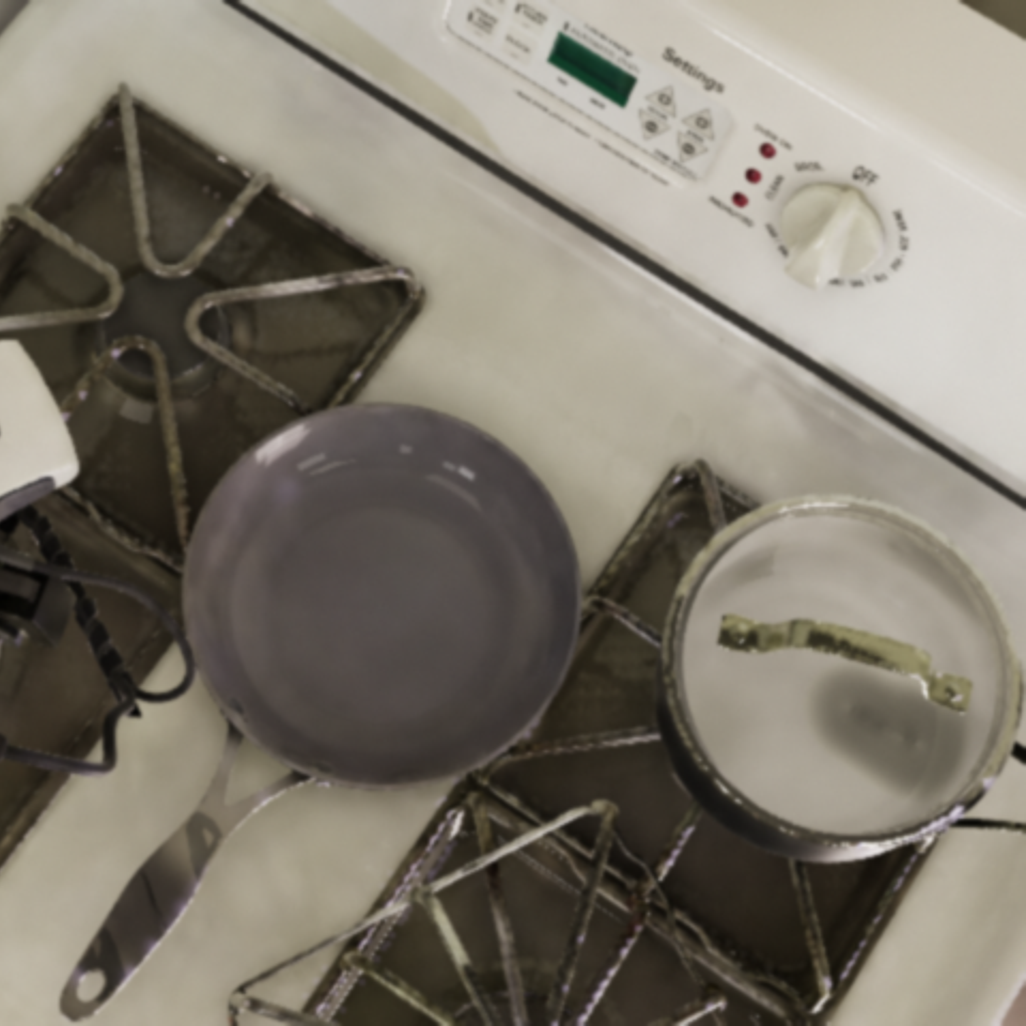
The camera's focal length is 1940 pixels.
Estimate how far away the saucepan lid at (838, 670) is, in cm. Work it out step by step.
Physical span: about 16.9 cm
Endpoints: (662, 670), (1019, 670)
Span in pixels = 1019 - 662 = 357 px
Distance = focal length * physical span / span in pixels = 1940 * 16.9 / 357 = 91.8 cm
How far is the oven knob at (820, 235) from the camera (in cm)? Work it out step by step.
Physical span: about 4.9 cm
Endpoints: (782, 238), (884, 232)
Span in pixels = sqrt((884 - 782)^2 + (238 - 232)^2) = 102 px
Distance = focal length * physical span / span in pixels = 1940 * 4.9 / 102 = 93.2 cm
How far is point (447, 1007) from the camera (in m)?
1.00
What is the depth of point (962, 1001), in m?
0.98
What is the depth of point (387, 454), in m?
1.06
